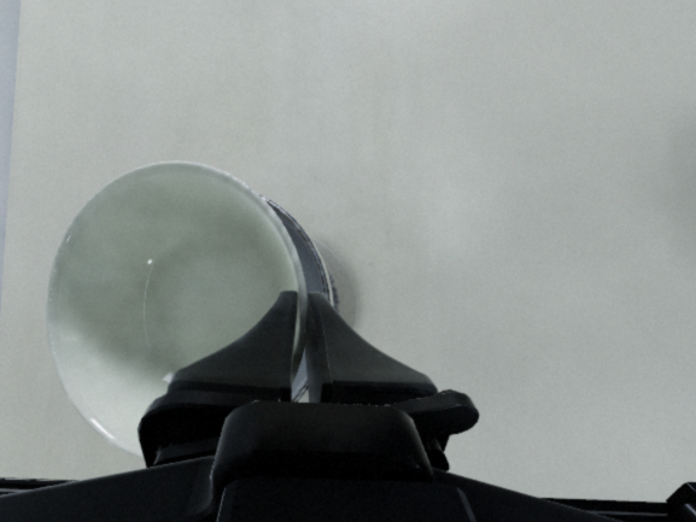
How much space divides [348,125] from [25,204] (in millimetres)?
397

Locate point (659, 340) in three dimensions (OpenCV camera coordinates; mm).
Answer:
(222, 62, 258)

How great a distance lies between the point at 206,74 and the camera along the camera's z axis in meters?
0.327

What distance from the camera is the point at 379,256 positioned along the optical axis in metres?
0.285

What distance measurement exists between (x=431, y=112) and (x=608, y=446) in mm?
298

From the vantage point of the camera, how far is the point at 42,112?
347 mm

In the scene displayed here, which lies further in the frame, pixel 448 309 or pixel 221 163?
pixel 221 163

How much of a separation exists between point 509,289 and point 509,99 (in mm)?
158

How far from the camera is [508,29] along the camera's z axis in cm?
30.0

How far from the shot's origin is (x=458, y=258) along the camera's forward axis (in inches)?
10.95

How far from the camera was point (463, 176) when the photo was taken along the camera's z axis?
0.942ft

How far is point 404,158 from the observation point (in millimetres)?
294

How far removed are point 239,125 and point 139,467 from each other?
37.0 centimetres

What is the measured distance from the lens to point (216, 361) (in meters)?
0.061

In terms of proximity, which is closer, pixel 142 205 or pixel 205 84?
pixel 142 205

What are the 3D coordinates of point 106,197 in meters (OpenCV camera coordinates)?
(-0.111, -0.028, 0.130)

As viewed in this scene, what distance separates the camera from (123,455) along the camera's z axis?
11.09 inches

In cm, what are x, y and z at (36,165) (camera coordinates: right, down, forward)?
(-38.2, -11.5, 33.8)

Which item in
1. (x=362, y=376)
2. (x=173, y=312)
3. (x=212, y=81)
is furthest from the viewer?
(x=212, y=81)

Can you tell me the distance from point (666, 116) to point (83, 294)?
1.347 feet

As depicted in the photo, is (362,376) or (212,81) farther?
(212,81)

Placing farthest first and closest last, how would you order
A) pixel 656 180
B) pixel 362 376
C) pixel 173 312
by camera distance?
pixel 656 180 > pixel 173 312 > pixel 362 376

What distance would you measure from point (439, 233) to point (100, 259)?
24.7 cm
